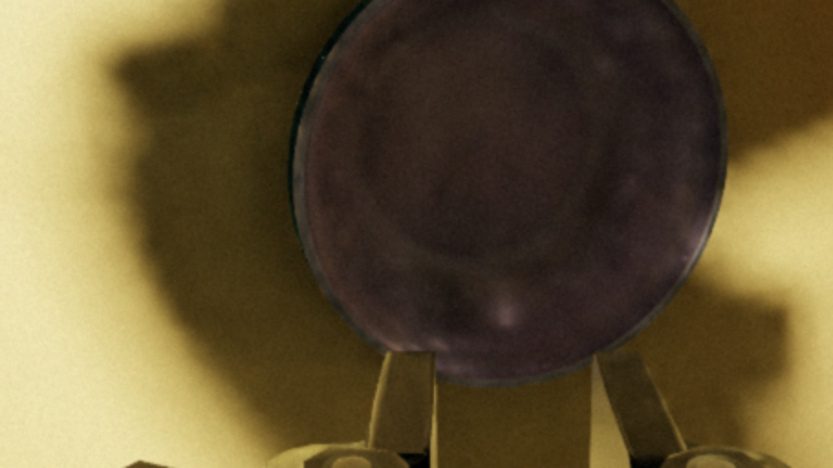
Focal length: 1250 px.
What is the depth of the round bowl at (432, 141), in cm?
33.8
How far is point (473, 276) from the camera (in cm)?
35.9
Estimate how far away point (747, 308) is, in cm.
40.1
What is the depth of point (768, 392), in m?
0.408
